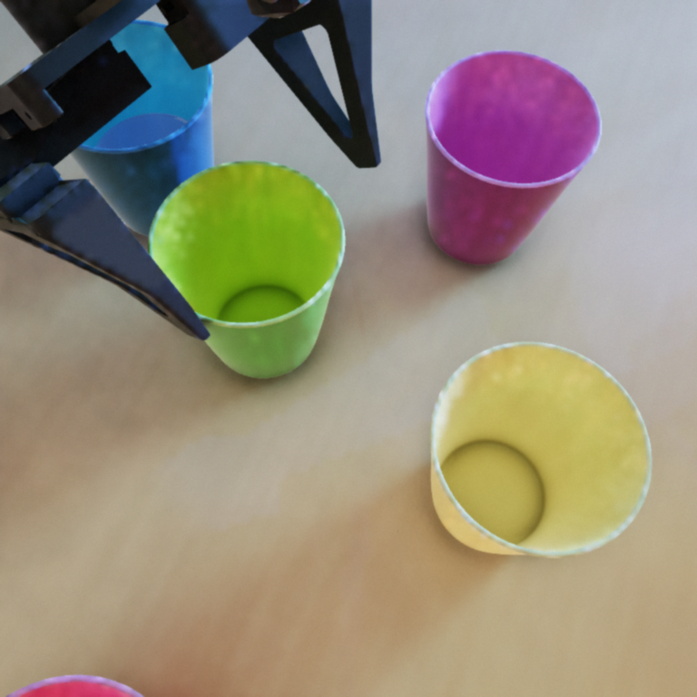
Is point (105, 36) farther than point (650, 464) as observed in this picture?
No

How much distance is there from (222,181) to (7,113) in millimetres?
88

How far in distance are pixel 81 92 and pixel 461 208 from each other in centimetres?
16.4

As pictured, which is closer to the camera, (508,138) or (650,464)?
(650,464)

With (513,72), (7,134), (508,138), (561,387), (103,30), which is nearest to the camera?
(103,30)

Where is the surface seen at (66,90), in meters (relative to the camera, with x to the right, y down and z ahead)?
(-0.094, -0.086, 0.227)

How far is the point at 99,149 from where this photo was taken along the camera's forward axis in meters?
0.280

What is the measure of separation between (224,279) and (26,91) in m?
0.159

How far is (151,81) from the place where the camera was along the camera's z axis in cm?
33.6

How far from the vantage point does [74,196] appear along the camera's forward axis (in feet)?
0.613

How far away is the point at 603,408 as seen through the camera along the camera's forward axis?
0.834 ft

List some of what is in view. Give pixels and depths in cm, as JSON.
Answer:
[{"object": "yellow plastic cup", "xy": [557, 449], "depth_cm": 29.1}, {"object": "purple plastic cup", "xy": [491, 103], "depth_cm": 33.1}, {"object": "green plastic cup", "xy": [251, 222], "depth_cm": 30.8}]

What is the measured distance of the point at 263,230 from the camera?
12.31 inches

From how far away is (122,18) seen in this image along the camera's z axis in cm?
18.7

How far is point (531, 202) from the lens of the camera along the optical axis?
0.294 m

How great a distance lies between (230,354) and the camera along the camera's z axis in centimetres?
29.2

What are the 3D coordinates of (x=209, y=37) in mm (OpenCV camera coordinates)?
(-41, -93, 202)

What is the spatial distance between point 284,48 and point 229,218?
7.4 cm
